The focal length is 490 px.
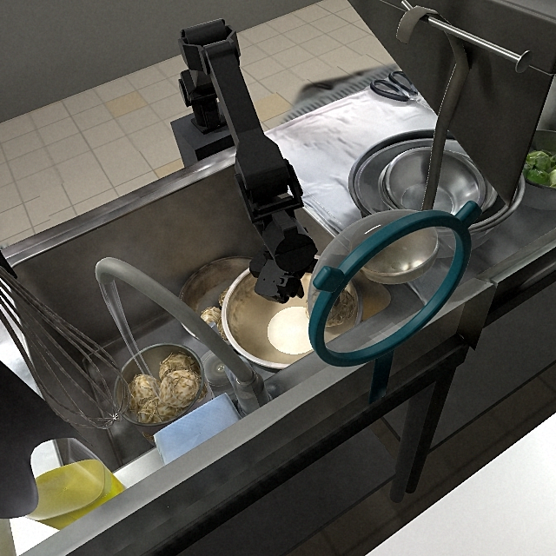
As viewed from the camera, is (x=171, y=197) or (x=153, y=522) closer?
(x=153, y=522)

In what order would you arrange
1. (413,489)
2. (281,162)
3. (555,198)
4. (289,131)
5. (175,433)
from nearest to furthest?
(175,433), (281,162), (555,198), (289,131), (413,489)

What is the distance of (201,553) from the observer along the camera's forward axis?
3.648 ft

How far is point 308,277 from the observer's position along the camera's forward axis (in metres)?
0.913

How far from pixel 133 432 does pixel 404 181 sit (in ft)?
2.313

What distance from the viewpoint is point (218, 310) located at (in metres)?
1.067

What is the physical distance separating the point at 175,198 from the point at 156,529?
2.004 ft

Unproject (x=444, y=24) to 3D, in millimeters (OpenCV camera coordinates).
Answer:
(123, -187, 359)

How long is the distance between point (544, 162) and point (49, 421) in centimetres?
79.9

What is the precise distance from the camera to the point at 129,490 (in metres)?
0.470

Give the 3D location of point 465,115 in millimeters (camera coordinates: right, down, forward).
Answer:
(168, -146, 437)

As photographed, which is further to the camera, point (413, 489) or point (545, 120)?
point (413, 489)

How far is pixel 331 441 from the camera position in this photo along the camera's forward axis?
61.4 cm

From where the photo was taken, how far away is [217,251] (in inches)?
44.17

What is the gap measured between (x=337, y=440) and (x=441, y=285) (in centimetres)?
25.4

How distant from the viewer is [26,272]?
902 mm

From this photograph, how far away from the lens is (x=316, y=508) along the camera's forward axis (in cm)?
114.4
